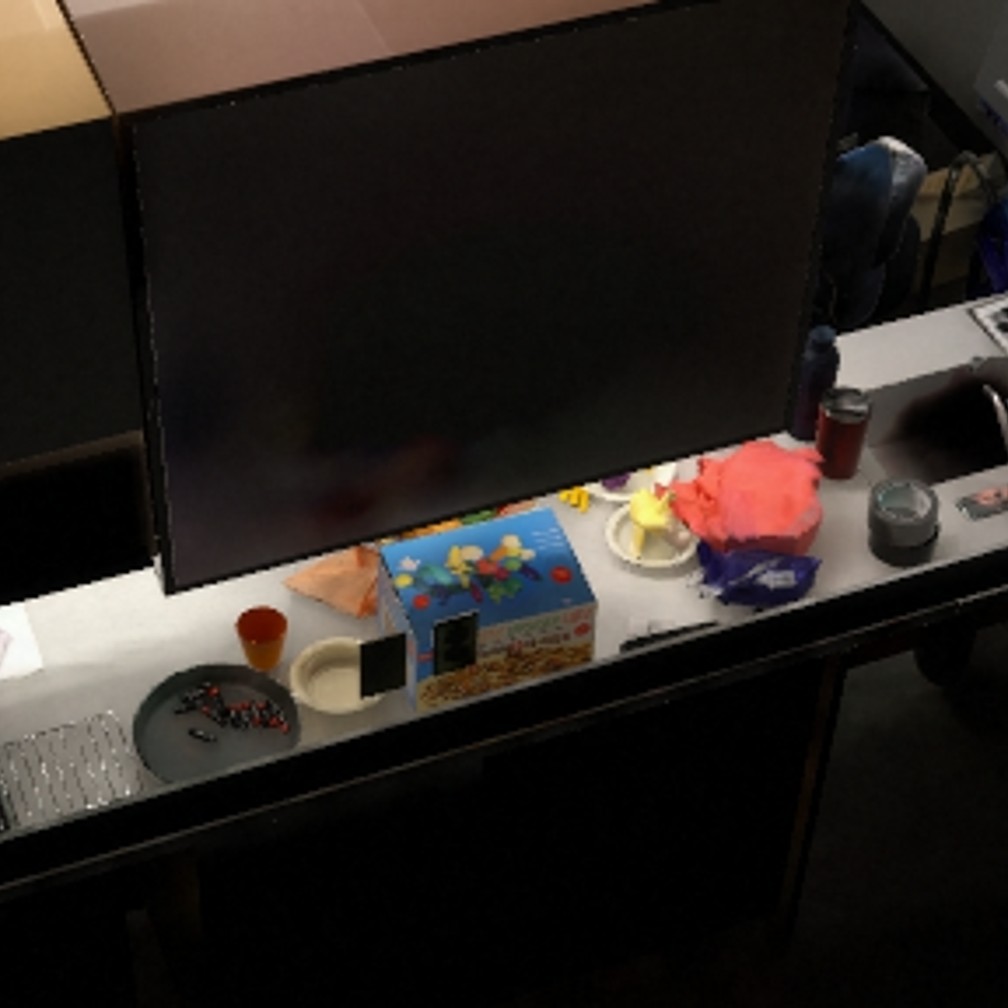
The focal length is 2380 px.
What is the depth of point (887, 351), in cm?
423.2
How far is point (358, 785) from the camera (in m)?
3.523
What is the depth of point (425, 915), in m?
3.825
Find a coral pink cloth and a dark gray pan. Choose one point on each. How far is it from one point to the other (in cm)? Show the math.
Coral pink cloth: pixel (754, 488), depth: about 384.3 cm
Dark gray pan: pixel (169, 757), depth: about 353.9 cm
Difference in the image plane: about 99.0 cm
Depth difference = 384.3 - 353.9 = 30.4 cm
Straight-line distance = sqrt(difference in the image plane^2 + depth difference^2) = sqrt(99.0^2 + 30.4^2) = 103.6 cm
